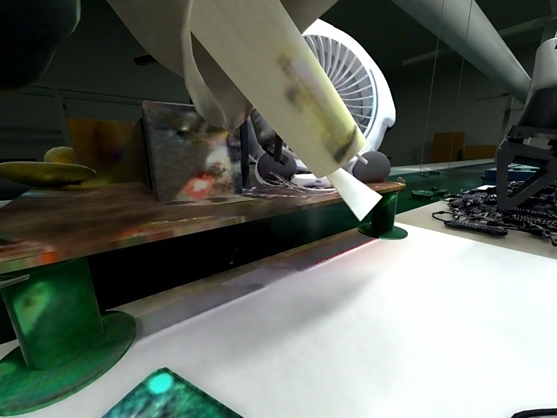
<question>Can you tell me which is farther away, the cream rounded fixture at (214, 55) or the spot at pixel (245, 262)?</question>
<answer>The spot at pixel (245, 262)</answer>
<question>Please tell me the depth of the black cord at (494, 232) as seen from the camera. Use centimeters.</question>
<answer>35.3 cm</answer>
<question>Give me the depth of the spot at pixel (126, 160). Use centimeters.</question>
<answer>40.1 cm</answer>
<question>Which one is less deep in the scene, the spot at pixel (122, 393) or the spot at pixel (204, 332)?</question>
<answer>The spot at pixel (122, 393)</answer>
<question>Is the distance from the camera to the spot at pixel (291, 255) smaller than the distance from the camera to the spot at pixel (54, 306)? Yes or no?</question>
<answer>No</answer>
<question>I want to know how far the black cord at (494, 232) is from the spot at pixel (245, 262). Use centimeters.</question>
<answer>39.2 cm</answer>
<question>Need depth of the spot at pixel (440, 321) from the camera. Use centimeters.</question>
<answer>17.8 cm</answer>
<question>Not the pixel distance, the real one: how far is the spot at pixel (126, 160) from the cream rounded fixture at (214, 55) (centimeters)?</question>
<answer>36.1 cm</answer>
